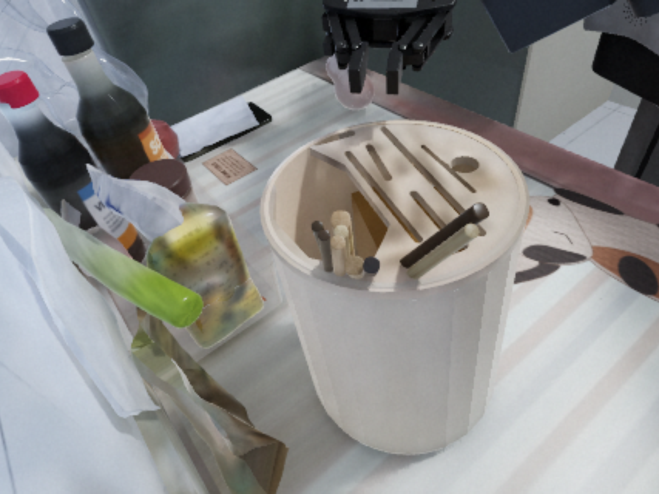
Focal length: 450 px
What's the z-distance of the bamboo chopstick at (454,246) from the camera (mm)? 171 mm
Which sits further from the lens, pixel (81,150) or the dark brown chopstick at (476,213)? pixel (81,150)
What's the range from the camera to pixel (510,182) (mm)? 253 mm
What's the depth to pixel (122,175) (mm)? 459 mm
